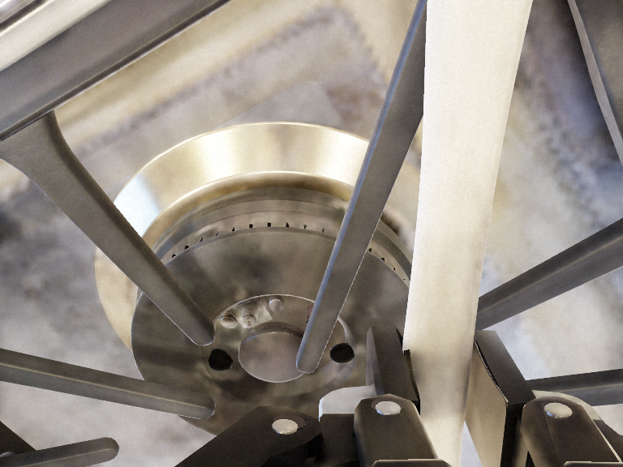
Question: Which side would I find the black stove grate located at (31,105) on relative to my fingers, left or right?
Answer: left

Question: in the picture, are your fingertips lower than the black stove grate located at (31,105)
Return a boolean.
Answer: True

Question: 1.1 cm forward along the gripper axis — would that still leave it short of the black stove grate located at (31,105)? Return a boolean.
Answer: True

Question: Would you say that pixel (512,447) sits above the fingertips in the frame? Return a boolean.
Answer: False

